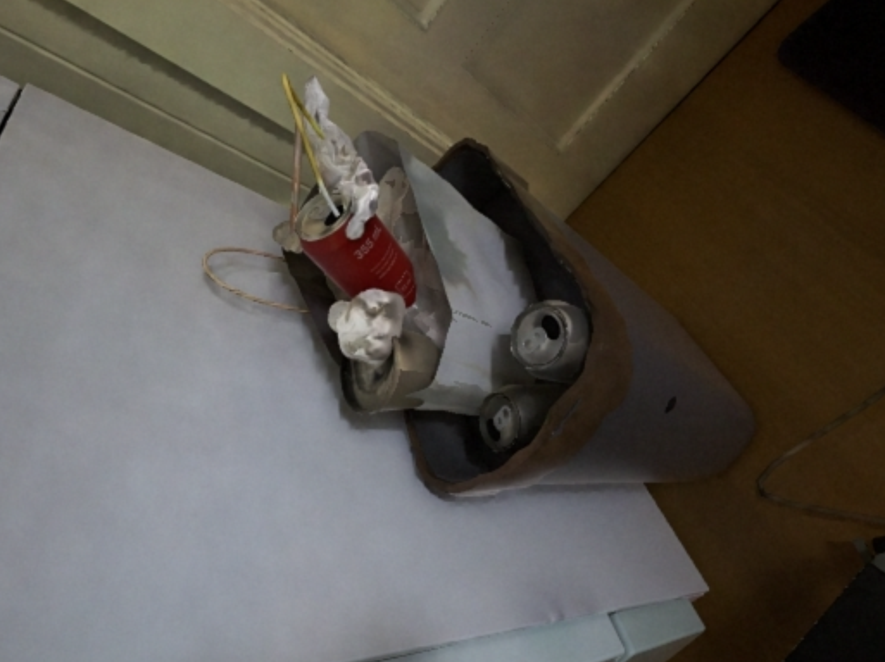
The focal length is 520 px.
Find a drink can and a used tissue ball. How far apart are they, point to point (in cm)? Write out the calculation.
Drink can: pixel (566, 342), depth ≈ 39.5 cm
Used tissue ball: pixel (356, 330), depth ≈ 40.0 cm
Gap in the image plane ≈ 16.2 cm
Depth gap = 40.0 − 39.5 = 0.5 cm
Total distance = √(gap in the image plane² + depth gap²) = √(16.2² + 0.5²) = 16.2 cm
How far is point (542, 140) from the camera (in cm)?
100.5
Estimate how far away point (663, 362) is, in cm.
51.3
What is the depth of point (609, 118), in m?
1.026
